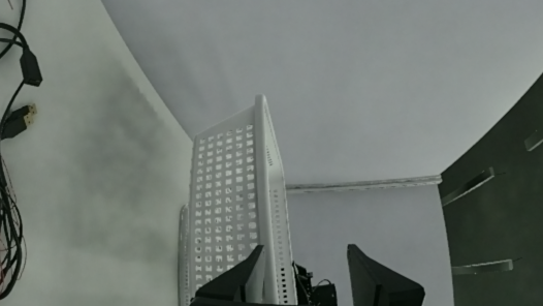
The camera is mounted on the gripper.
Q: right of the claw: the white plastic basket at (272, 175)?
(a) No
(b) Yes
A: (a)
Q: find the forward offset of the white plastic basket at (272, 175) from the fingertips along the tool axis
(a) 60.5 cm
(b) 11.2 cm
(c) 34.5 cm
(d) 19.7 cm
A: (c)
Q: Relative to the gripper, is the point at (181, 49) on the left?
(a) No
(b) Yes
A: (b)
